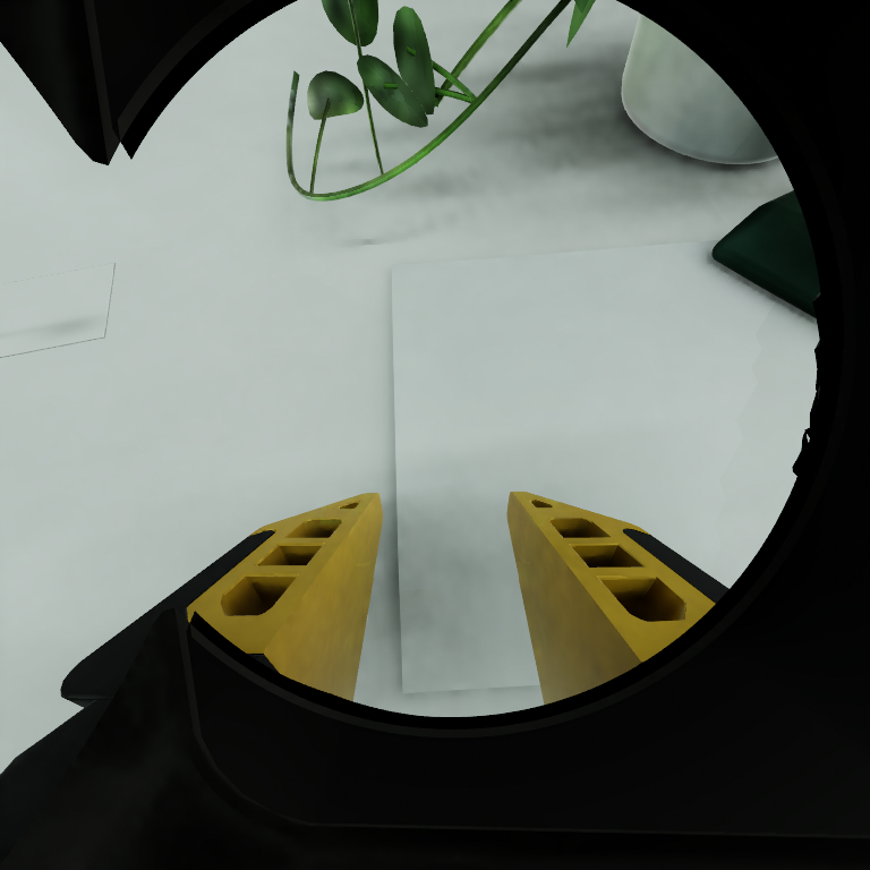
**Exercise: find the lateral displacement from the fingertips to the green plant at (342,96). Roughly is fine.**
6 cm to the left.

**In gripper-forward terms, how far away is the green plant at (342,96) from the tips? Roughly is fine.**
19 cm.

**Left or right: which way must the jaws travel to line up with pixel (676,517)?**
Right.

